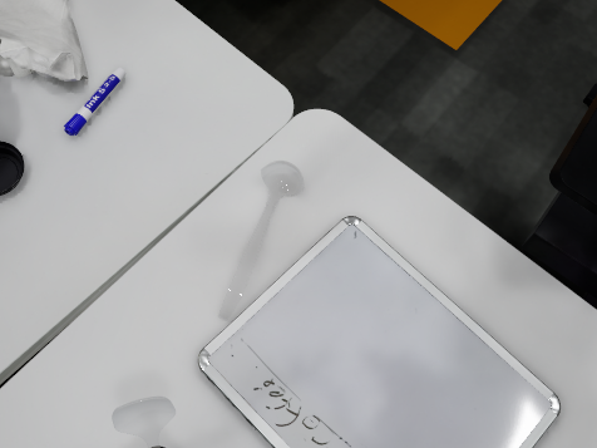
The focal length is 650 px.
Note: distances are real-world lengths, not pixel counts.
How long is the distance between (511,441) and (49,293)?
58.3 centimetres

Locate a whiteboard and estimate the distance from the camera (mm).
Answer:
[358, 404], 764 mm

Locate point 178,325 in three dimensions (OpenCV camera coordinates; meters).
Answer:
(-0.147, 0.125, 0.805)

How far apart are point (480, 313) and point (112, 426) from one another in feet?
1.539

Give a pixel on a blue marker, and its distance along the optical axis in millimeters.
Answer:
(103, 90), 925 millimeters

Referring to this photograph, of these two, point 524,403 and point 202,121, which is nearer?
point 524,403

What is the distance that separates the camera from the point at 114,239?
33.42 inches

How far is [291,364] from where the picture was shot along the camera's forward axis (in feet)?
2.557

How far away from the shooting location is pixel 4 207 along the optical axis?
2.820 feet

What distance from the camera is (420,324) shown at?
80.8 centimetres

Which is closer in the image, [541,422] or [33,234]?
[541,422]

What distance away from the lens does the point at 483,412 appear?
30.18 inches

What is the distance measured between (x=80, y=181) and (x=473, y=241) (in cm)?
53.3

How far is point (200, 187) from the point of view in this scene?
0.887 m

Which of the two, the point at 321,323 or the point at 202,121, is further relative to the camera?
the point at 202,121

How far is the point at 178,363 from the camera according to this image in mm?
786

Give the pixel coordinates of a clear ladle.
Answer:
(276, 180)

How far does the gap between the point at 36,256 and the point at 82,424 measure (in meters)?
0.221

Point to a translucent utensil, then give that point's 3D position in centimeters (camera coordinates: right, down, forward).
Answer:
[143,422], at (-14.9, 19.1, 63.3)

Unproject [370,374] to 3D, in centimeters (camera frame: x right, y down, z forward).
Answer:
(8.7, 18.1, 77.9)

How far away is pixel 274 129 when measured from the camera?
93.4 cm
